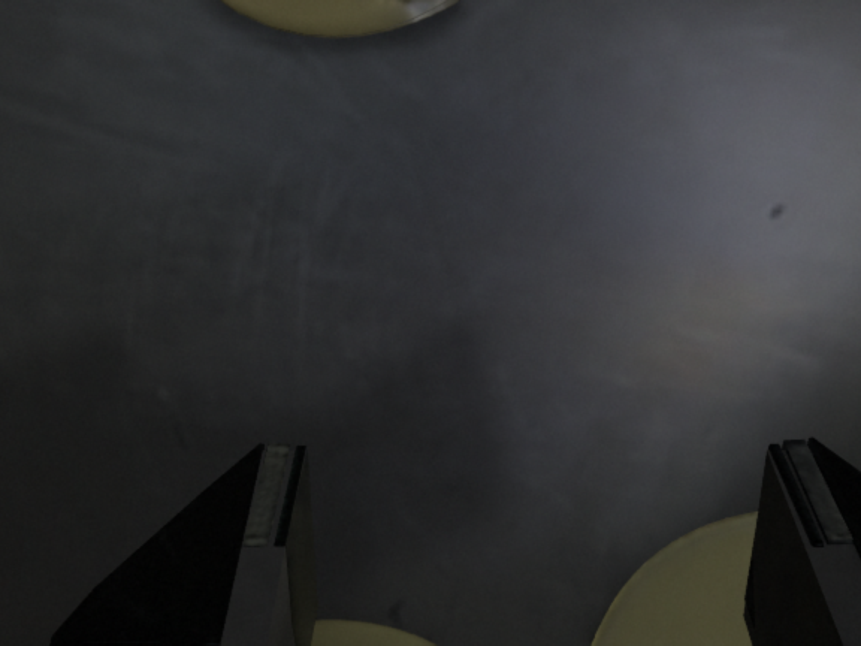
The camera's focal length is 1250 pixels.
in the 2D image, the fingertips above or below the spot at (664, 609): Above
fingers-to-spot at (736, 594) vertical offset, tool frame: Down: 6.4 cm
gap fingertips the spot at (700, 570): 9.4 cm
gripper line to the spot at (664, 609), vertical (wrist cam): Down: 6.7 cm
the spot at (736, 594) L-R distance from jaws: Right: 4.6 cm
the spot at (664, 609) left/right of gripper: Right
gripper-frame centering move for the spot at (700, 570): Right: 3.9 cm; down: 5.9 cm
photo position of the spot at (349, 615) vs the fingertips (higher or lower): Lower
